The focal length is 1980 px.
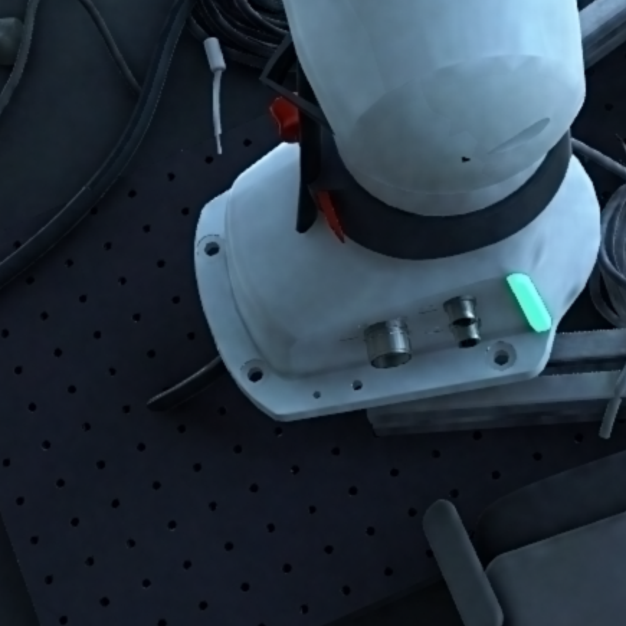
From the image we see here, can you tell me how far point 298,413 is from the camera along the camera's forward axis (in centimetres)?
106.2

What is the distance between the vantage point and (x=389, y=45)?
0.711 metres

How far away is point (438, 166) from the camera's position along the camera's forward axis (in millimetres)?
730

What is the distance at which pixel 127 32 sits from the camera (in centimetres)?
125.5

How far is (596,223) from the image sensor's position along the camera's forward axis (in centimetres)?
107.4

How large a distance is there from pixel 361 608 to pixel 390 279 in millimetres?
211

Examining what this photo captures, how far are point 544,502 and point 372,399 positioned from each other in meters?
0.108

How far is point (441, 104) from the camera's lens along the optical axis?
2.327 feet

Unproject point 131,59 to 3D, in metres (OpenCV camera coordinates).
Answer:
(-0.114, -0.159, 1.248)

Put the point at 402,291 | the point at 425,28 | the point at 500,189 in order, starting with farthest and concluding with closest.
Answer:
1. the point at 402,291
2. the point at 500,189
3. the point at 425,28

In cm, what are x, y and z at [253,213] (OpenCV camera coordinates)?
(-3.1, -5.2, 103.5)

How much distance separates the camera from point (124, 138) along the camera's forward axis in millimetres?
1201

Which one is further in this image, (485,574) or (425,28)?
(485,574)

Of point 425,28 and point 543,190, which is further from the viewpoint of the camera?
point 543,190

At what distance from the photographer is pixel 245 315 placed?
3.491ft

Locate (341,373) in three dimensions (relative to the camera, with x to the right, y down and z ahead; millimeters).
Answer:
(15, 32, 1064)

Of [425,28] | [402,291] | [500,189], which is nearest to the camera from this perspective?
[425,28]

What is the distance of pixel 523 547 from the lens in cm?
101.4

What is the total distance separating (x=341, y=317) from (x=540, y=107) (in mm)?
306

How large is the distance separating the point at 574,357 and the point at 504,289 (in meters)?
0.091

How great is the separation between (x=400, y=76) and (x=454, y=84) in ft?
0.063

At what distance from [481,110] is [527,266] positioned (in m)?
0.287
